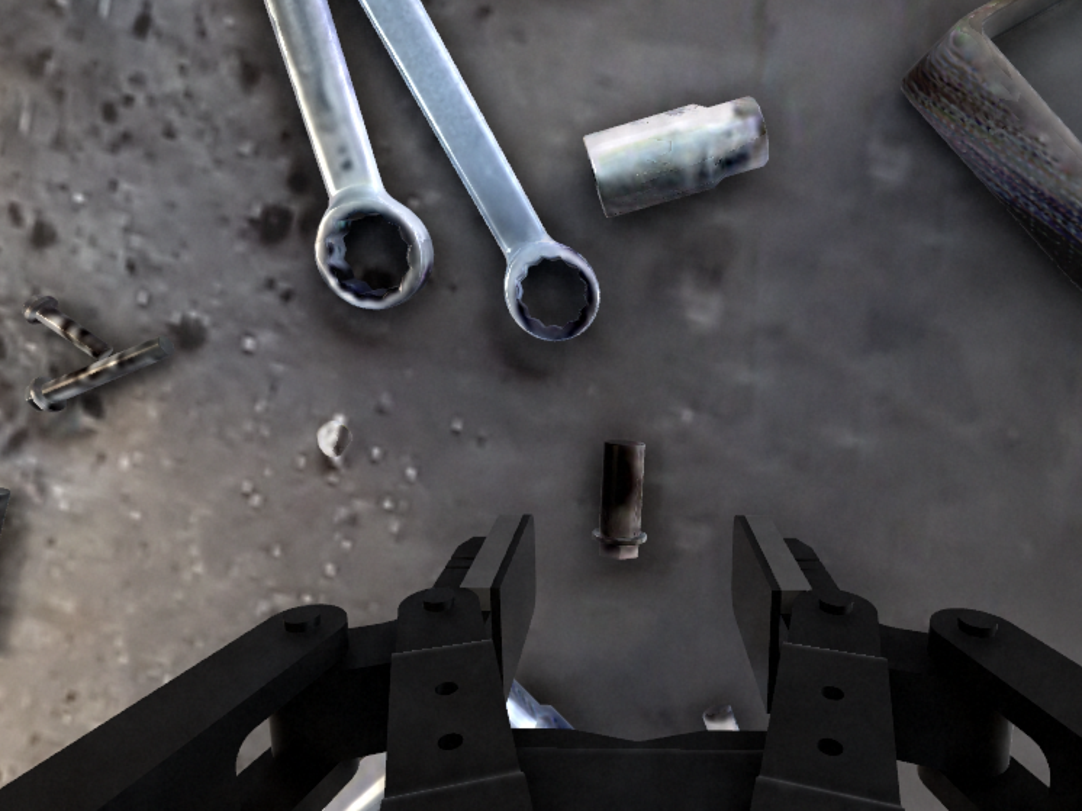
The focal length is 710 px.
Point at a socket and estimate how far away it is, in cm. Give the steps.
Location: (618, 166)
Edges: (593, 177), (765, 128)
Apparent size = √((765 - 593)² + (177 - 128)²) = 179 px
Actual size ≈ 4.3 cm
Depth = focal length × actual size / apparent size = 710 × 4.3 / 179 = 17.1 cm
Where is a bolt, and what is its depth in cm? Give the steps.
Location: (628, 478)
Edges: (619, 439), (619, 560)
Apparent size = 560 - 439 = 121 px
Actual size ≈ 3.1 cm
Depth = focal length × actual size / apparent size = 710 × 3.1 / 121 = 18.2 cm
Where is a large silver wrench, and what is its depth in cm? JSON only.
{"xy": [422, 51], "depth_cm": 17.9}
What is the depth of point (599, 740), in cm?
8.0
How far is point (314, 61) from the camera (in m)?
0.177
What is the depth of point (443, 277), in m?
0.192
